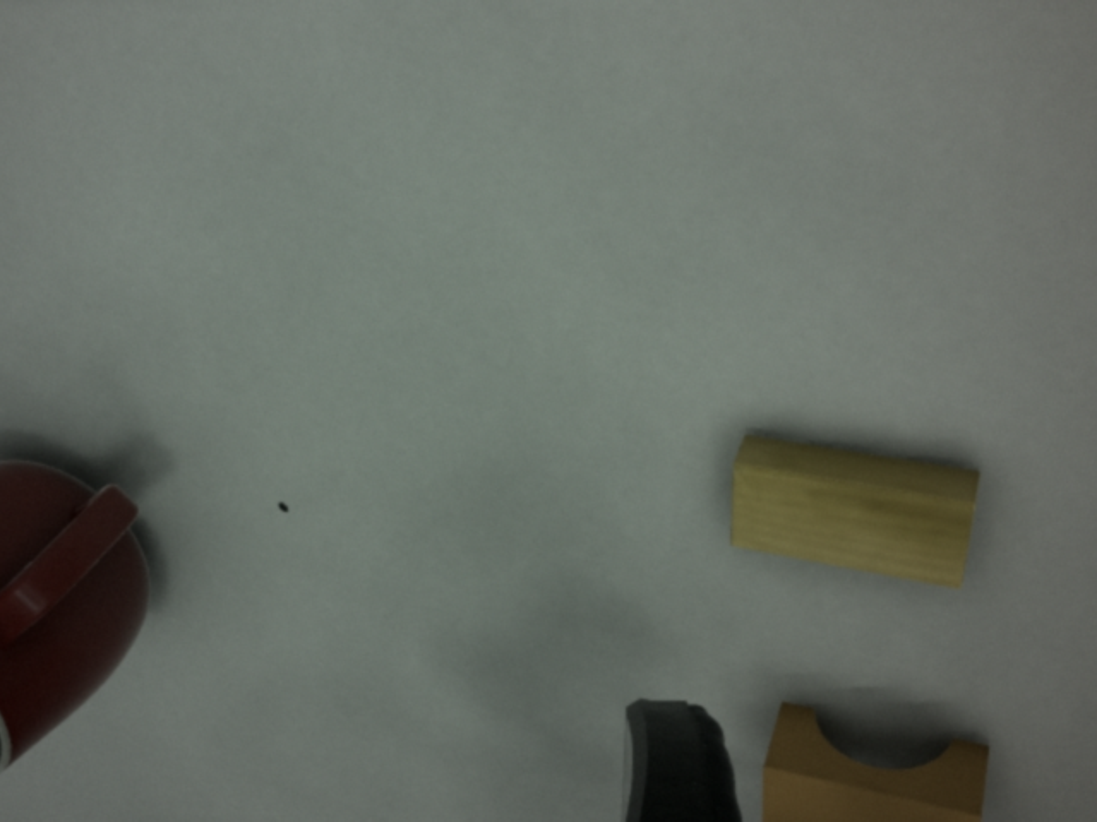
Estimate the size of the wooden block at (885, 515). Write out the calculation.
Physical size ~ 5.8 cm
Opposite edges: (732, 490), (971, 530)
Size in pixels = sqrt((971 - 732)**2 + (530 - 490)**2) = 242 px
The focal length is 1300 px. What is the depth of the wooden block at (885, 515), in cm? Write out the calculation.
Distance from the camera = focal length * physical size / size in pixels = 1300 * 5.8 / 242 = 31.2 cm
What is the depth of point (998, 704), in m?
0.359
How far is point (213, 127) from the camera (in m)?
0.354
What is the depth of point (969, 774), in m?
0.359
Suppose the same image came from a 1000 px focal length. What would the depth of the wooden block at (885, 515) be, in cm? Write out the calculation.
Distance from the camera = focal length * physical size / size in pixels = 1000 * 5.8 / 242 = 24.0 cm
